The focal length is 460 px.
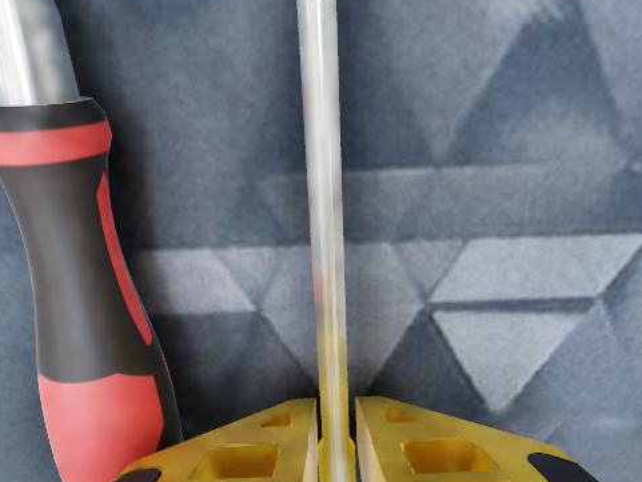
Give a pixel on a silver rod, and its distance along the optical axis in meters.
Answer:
(334, 411), 0.077 meters

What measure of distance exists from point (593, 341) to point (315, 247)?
0.057m

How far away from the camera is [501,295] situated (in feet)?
0.265

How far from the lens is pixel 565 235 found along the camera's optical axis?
0.076m

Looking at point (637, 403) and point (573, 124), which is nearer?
point (573, 124)

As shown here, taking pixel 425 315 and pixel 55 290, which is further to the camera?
pixel 425 315

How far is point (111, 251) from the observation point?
0.214 feet

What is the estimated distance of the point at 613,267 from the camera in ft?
0.258

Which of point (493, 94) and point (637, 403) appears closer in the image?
point (493, 94)

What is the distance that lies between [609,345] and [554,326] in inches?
0.46

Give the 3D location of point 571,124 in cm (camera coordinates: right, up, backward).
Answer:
(3.8, 1.8, -6.9)

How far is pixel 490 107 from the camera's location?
0.224 ft

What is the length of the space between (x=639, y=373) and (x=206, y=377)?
0.083 meters

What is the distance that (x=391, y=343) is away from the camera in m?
0.085

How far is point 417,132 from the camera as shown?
7.0 cm

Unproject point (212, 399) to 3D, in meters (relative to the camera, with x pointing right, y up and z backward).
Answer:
(-0.021, -0.031, -0.090)

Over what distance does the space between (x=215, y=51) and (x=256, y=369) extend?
0.056 metres

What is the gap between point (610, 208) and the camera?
75 millimetres
